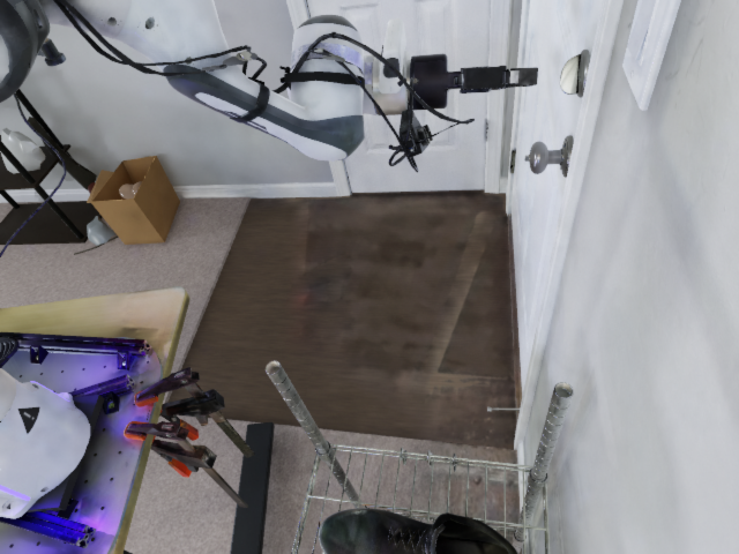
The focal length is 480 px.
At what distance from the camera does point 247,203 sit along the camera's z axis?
2.355 m

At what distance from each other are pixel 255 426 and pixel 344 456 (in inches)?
11.69

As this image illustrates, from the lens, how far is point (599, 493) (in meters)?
0.558

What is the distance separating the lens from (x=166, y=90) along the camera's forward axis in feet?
6.537

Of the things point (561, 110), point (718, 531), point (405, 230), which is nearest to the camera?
point (718, 531)

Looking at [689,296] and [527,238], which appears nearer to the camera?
[689,296]

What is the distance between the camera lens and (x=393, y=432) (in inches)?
59.09

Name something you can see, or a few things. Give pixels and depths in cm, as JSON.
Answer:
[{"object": "wire rack", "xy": [323, 453], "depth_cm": 88.2}, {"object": "open carton", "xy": [134, 211], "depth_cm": 211.3}]

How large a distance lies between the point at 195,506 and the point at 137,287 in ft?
3.378

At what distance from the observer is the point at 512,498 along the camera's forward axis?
1320 mm

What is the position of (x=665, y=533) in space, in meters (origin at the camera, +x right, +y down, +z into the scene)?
(0.227, 0.197, 0.369)

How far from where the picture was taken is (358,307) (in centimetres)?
183.9

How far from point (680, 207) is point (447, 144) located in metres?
1.734

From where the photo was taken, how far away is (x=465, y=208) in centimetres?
210.0

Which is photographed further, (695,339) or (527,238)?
(527,238)

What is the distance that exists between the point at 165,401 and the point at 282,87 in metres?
1.416

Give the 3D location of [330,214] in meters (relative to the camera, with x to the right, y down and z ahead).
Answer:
(-0.178, -0.290, 2.215)

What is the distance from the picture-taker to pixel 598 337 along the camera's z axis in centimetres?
56.8
